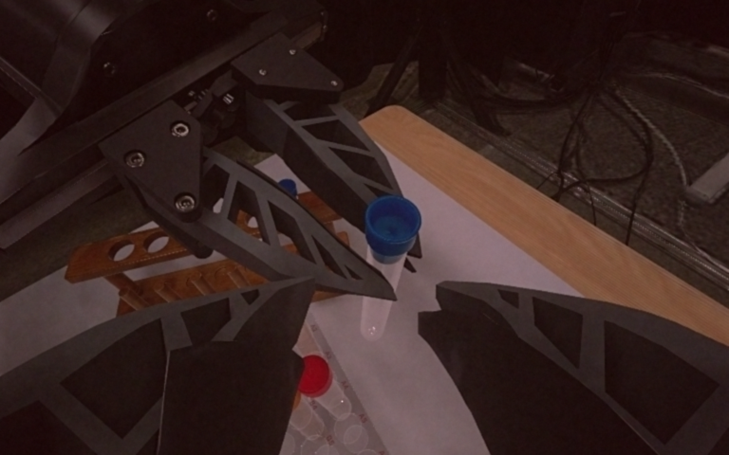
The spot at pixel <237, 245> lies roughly 4.6 centimeters from the fingertips.
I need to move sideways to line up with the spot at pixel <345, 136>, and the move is 0.9 centimeters to the left.
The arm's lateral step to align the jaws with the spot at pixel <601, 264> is 24.1 centimeters to the right.
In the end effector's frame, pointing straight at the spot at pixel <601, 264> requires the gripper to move down.
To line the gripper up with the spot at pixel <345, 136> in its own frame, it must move 4.1 centimeters up.
